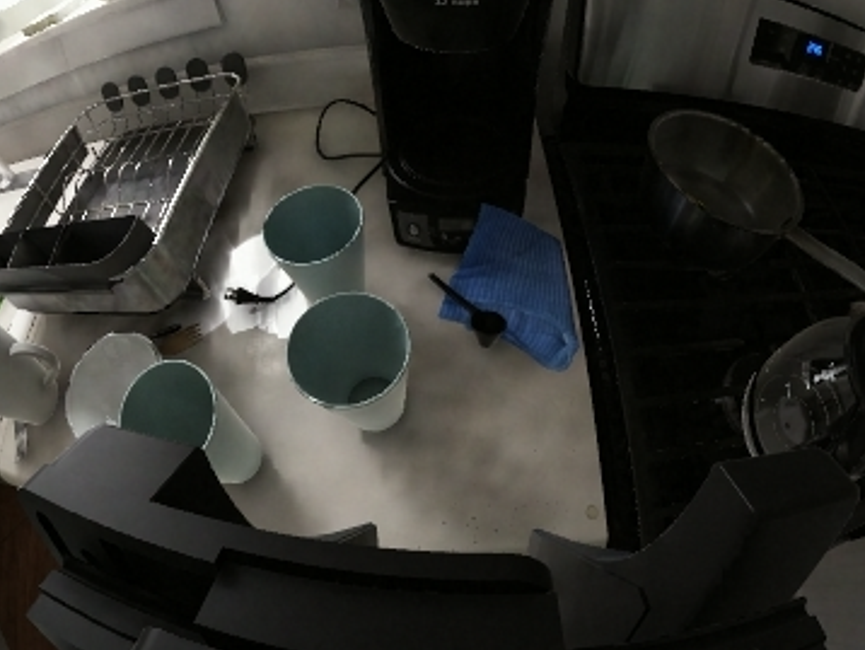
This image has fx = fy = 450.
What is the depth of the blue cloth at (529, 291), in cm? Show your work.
True size ≈ 13.4 cm
Opposite edges: (461, 257), (572, 312)
Size in pixels = √((572 - 461)² + (312 - 257)²) = 124 px
Distance from the camera = focal length · true size / size in pixels = 450 · 13.4 / 124 = 48.6 cm
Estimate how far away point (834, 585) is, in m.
0.636
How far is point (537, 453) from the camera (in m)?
0.382
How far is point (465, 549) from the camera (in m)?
0.336
